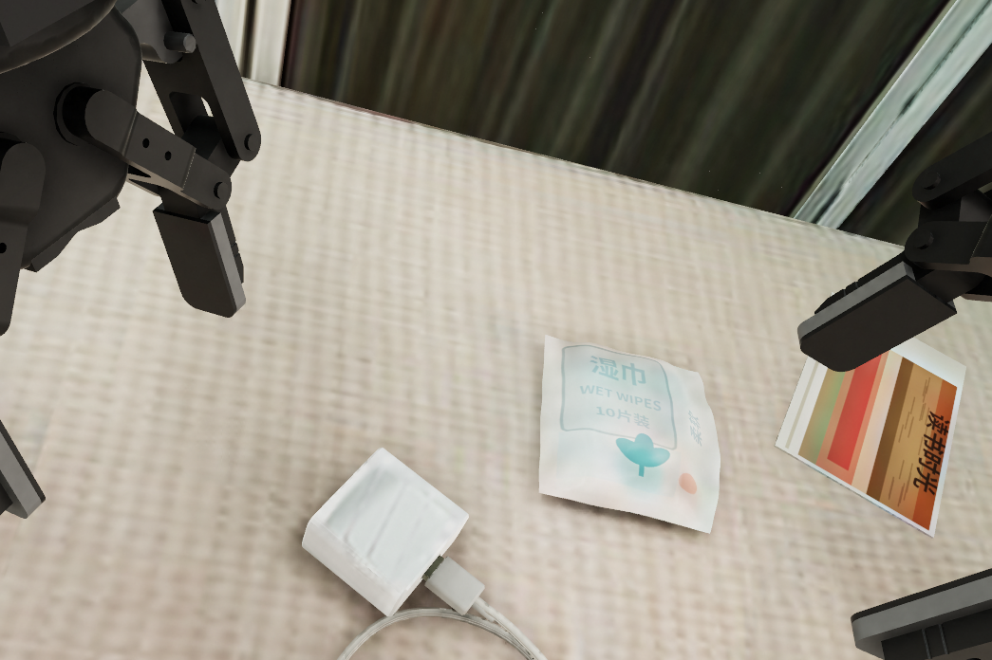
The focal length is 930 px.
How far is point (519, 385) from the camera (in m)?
0.483
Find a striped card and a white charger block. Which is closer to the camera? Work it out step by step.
Striped card: at (832, 431), depth: about 51.4 cm
White charger block: at (373, 507), depth: about 39.2 cm
Comparison: 39.2 < 51.4
Answer: white charger block
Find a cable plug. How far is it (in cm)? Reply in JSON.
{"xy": [459, 582], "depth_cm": 39.3}
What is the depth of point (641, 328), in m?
0.526
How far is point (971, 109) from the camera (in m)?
0.641
